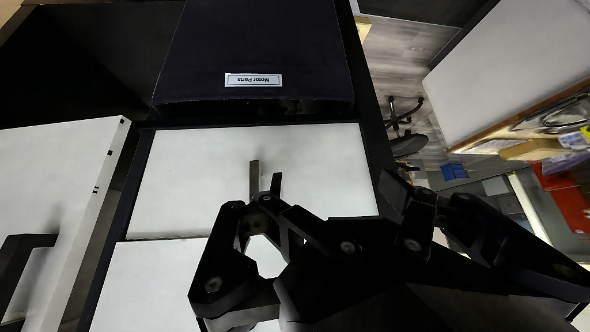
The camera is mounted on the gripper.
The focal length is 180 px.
* **camera proximity the point at (x=277, y=283) vs the swivel chair @ (x=409, y=154):** the point at (x=277, y=283)
* **estimated depth of the point at (x=132, y=102):** 65.2 cm
* **distance camera to the point at (x=479, y=282):** 6.3 cm
* **distant one of the point at (x=212, y=320), the point at (x=1, y=163):** the point at (x=1, y=163)
* **the point at (x=155, y=210) camera distance:** 24.2 cm
* **camera depth of the point at (x=5, y=331):** 15.9 cm
* **3D dist the swivel chair @ (x=409, y=154) to the point at (x=5, y=331):** 212.1 cm
